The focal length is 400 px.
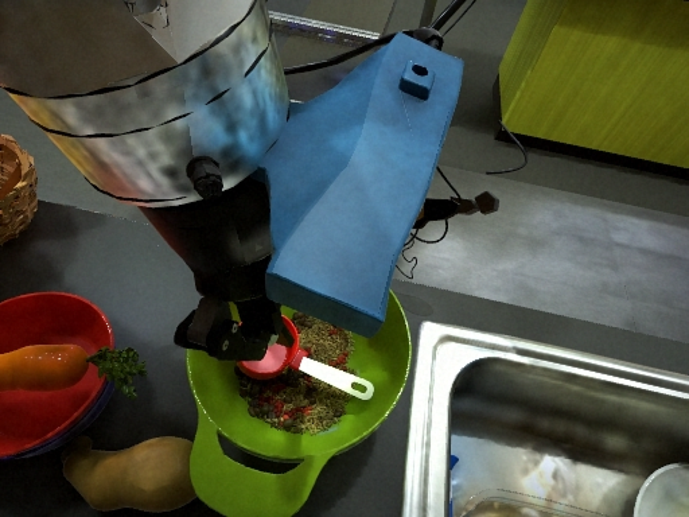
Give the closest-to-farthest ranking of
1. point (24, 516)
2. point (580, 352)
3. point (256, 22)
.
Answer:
point (256, 22), point (24, 516), point (580, 352)

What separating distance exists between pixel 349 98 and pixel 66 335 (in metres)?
0.385

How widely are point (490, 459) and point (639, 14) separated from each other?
1.781 m

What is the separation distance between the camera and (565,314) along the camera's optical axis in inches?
59.23

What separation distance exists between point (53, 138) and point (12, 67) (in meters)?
0.028

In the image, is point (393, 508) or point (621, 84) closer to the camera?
point (393, 508)

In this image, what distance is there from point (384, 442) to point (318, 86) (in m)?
0.583

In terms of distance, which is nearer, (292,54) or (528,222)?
(292,54)

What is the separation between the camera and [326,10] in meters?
0.874

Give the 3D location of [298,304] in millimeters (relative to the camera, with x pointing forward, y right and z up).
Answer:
(127, -15, -15)

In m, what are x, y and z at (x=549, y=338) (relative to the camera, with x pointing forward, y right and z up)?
(0.460, 0.237, -0.092)

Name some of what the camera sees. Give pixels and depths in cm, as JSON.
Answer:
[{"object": "butternut squash", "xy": [109, 482], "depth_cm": 30.1}, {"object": "blue bowl", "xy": [69, 434], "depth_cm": 33.0}, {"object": "orange carrot", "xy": [58, 374], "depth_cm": 31.3}, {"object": "green bowl", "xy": [236, 485], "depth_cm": 26.9}]

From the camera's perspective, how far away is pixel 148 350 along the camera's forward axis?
1.331 ft

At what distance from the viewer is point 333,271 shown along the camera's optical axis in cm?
11.8

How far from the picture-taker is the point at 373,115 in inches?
5.92

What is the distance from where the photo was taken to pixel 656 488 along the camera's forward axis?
477 millimetres

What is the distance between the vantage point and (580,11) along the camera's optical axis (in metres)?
1.516

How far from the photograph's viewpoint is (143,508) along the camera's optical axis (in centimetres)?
29.8
